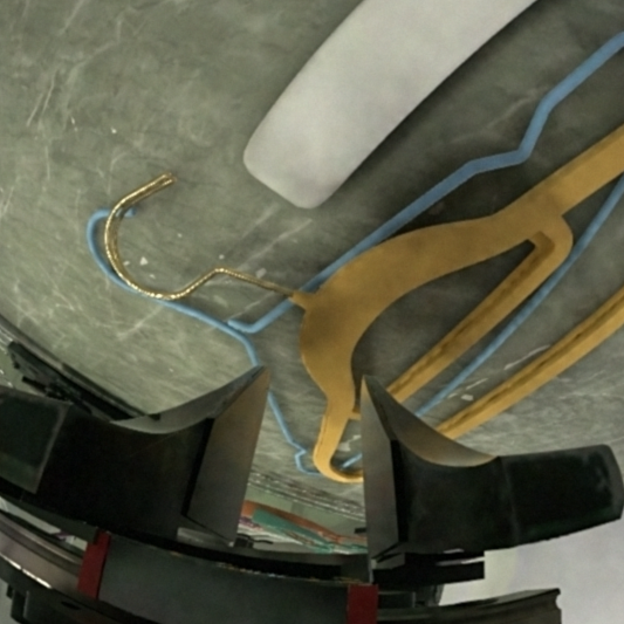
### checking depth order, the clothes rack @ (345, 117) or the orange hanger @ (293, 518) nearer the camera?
The clothes rack.

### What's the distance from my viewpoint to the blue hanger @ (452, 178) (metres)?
0.092 metres.

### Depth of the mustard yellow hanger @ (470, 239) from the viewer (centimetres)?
9.8 centimetres.

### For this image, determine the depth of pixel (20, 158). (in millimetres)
124 millimetres.

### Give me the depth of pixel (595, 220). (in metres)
0.090 metres.

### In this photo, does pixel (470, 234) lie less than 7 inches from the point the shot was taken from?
Yes.

